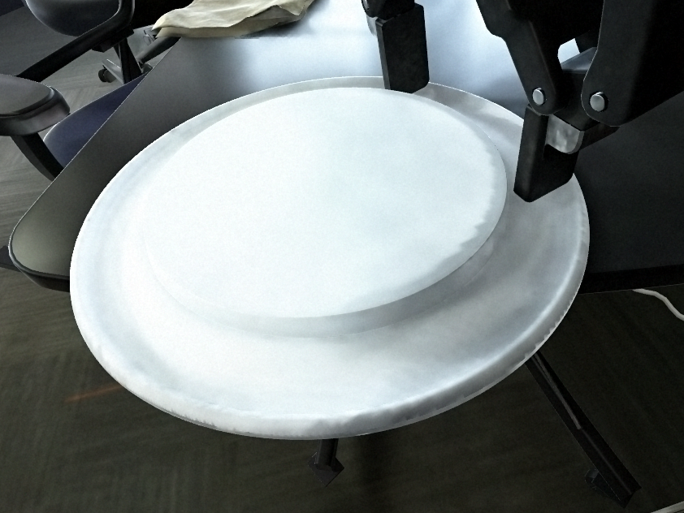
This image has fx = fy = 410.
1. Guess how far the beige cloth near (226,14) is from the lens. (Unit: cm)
About 32.3 centimetres
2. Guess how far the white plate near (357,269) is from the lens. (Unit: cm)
About 12.3 centimetres
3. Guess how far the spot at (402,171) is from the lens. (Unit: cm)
About 15.2 centimetres
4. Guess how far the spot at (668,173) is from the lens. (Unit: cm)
About 15.6 centimetres
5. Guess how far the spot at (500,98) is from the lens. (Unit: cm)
About 20.8 centimetres
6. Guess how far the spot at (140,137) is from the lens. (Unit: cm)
About 22.0 centimetres
